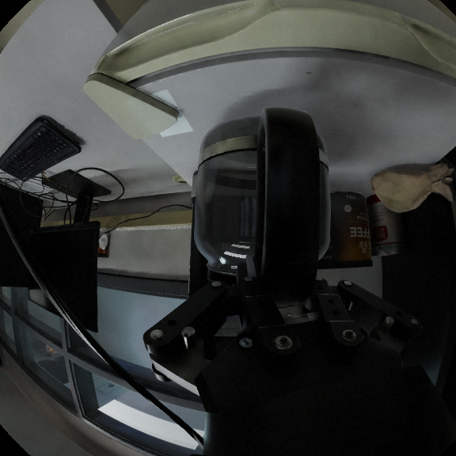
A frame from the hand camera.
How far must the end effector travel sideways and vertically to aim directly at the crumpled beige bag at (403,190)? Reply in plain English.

Just 25.4 centimeters to the right and 6.2 centimeters up.

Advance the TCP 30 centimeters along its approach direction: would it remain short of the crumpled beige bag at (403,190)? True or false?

False.

